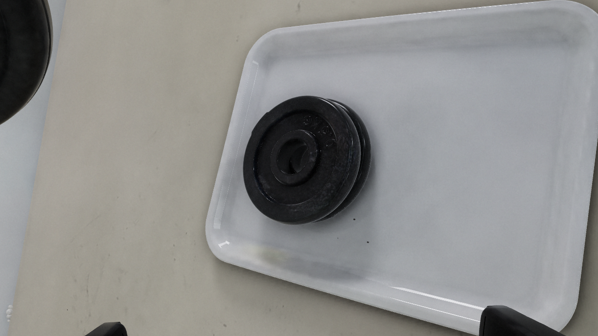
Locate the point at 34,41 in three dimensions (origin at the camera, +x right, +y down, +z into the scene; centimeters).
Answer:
(-8.9, -4.2, 15.3)

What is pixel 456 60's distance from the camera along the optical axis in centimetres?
30.7

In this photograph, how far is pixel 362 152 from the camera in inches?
12.28

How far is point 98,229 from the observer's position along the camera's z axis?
1.574ft

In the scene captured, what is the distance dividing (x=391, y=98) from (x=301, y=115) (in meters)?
0.065

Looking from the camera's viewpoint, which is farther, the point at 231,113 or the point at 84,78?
the point at 84,78

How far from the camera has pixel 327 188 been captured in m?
0.302

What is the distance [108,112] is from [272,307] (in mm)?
315

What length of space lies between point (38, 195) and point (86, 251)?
0.135 meters

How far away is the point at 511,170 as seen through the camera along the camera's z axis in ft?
0.893

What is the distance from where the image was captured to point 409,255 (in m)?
0.292

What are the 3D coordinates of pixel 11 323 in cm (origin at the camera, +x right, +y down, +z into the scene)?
(-33.1, 17.9, 52.4)

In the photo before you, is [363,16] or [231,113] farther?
[231,113]

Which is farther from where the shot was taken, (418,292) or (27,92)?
(418,292)

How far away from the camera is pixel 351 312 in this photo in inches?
12.14

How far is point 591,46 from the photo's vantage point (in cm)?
25.7

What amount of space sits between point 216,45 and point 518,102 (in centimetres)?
28.5
